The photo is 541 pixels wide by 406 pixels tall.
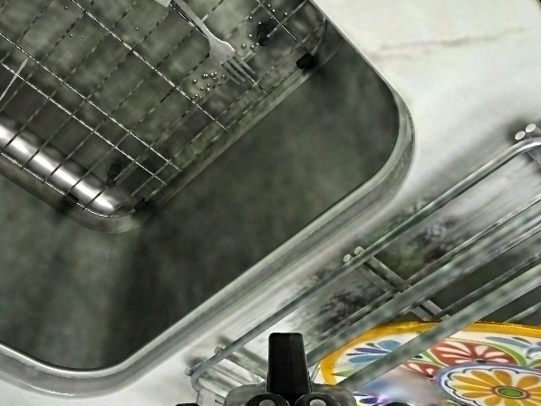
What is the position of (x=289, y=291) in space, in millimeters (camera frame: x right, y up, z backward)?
(15, -69, -455)

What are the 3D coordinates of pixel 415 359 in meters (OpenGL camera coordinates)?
(0.099, -0.107, -0.397)

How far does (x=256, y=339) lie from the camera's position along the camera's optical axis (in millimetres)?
490

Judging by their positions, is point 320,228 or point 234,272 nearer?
point 320,228

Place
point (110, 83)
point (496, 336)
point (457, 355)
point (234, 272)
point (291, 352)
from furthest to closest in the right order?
point (110, 83) > point (234, 272) > point (457, 355) > point (496, 336) > point (291, 352)

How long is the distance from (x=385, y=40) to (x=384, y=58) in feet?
0.04

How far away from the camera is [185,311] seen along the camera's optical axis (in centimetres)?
51.1

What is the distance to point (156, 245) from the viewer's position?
24.42 inches

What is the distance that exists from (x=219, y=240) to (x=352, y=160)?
0.15 m

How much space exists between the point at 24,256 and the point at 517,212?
0.46 metres

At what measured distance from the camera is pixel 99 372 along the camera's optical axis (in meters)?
0.55

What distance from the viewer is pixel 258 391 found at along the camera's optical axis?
0.16m

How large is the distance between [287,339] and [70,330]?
45.2 centimetres

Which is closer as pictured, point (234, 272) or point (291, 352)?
point (291, 352)

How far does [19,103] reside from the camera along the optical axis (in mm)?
621

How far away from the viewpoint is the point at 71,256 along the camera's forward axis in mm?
635

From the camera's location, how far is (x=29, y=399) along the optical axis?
532 mm
